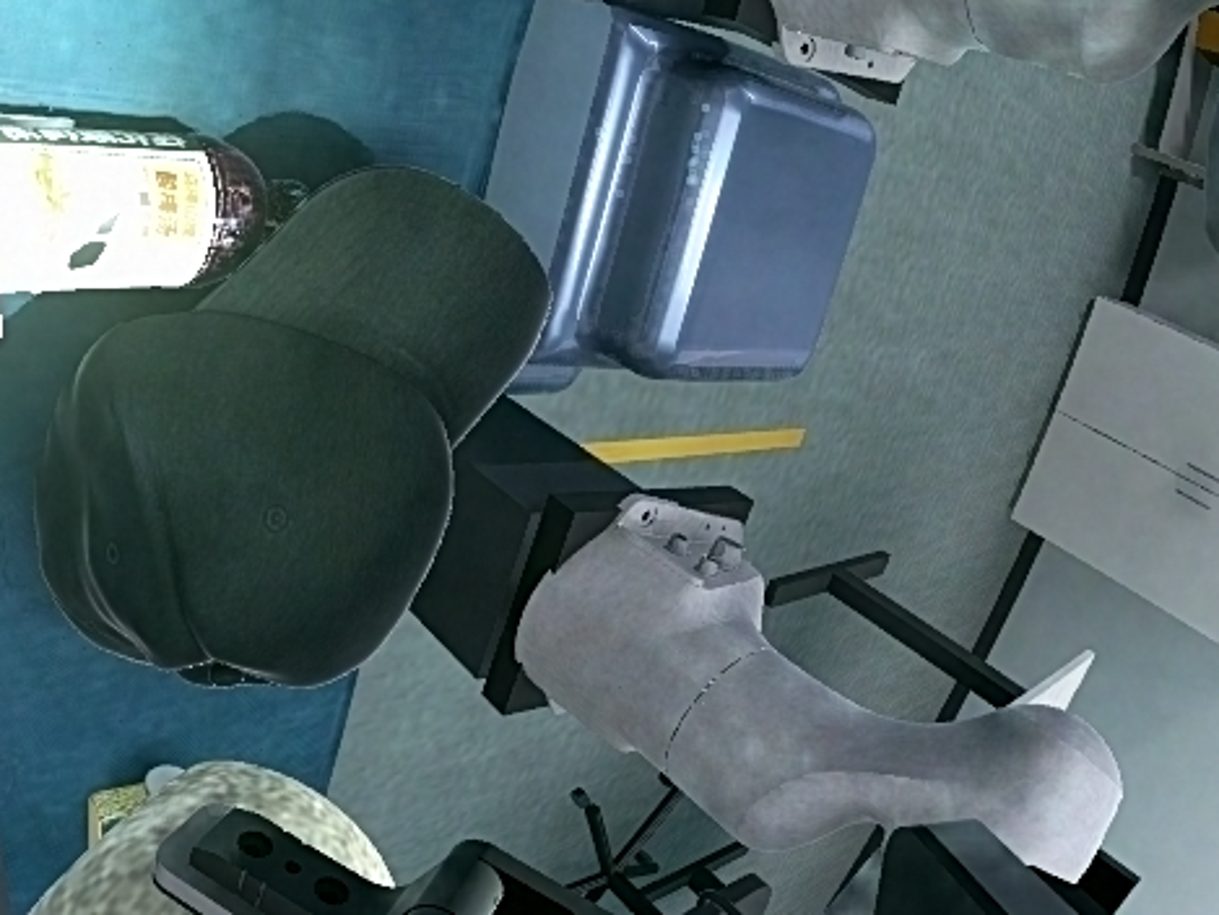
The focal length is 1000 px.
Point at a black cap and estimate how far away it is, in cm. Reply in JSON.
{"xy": [346, 341], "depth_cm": 41.1}
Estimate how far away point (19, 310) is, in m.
0.417
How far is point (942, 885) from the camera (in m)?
0.065
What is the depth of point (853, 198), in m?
0.715
